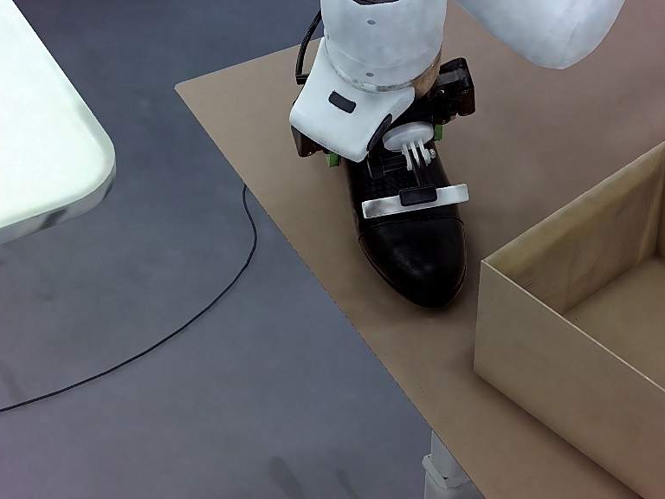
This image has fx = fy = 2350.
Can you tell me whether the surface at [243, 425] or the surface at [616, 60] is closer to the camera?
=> surface at [616, 60]
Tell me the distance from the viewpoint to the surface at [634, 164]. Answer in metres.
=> 1.83
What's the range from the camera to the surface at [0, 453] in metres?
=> 2.93
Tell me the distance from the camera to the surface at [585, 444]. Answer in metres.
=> 1.76
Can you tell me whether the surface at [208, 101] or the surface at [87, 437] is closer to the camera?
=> surface at [208, 101]
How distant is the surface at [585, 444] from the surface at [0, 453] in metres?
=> 1.32
